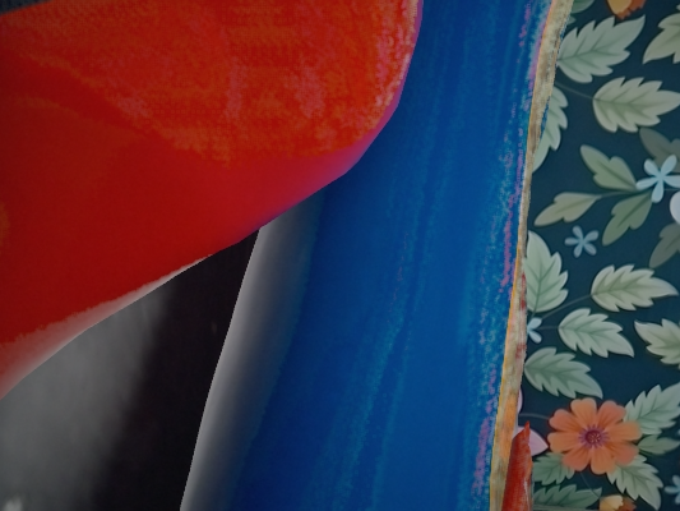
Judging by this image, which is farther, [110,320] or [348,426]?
[110,320]

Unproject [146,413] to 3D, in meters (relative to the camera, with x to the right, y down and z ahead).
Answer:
(-0.027, 0.022, 0.104)

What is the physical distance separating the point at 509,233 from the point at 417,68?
23 millimetres

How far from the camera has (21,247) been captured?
1.79 inches

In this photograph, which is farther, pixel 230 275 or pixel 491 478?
pixel 230 275

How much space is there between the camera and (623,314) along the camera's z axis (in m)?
0.683

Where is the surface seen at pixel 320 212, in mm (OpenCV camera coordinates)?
(-2, -5, 82)

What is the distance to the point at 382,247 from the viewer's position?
0.257 feet

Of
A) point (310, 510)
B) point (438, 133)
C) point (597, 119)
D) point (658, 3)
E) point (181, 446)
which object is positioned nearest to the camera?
point (310, 510)

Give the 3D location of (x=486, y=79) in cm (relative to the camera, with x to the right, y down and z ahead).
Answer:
(1.8, -2.2, 9.2)

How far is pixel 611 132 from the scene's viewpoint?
24.65 inches

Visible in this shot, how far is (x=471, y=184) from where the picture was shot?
0.280ft

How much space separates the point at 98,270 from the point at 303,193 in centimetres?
1.7

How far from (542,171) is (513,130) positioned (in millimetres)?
583

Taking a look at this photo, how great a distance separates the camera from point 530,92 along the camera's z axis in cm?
10.3

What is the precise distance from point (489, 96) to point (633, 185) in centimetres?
59.6

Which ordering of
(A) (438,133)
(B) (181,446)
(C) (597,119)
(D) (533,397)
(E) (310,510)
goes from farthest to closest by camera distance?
1. (D) (533,397)
2. (C) (597,119)
3. (B) (181,446)
4. (A) (438,133)
5. (E) (310,510)

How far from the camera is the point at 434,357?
0.244 ft

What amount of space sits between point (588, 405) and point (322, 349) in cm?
71.2

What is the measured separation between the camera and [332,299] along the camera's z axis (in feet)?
0.248

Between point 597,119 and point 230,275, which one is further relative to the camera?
point 597,119

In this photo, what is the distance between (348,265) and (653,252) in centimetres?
64.0

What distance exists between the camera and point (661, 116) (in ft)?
2.007
